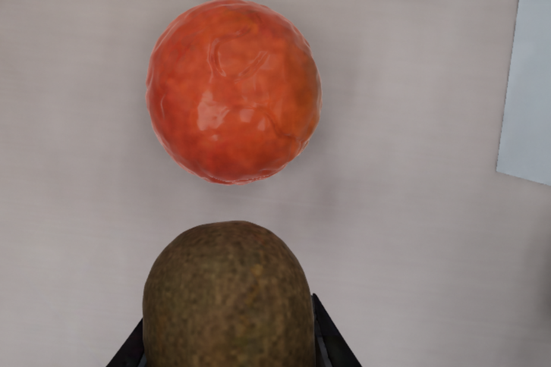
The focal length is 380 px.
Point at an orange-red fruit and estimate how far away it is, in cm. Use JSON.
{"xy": [225, 92], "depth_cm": 13.1}
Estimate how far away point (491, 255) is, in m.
0.22
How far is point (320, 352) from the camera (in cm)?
10.6
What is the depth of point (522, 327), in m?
0.23
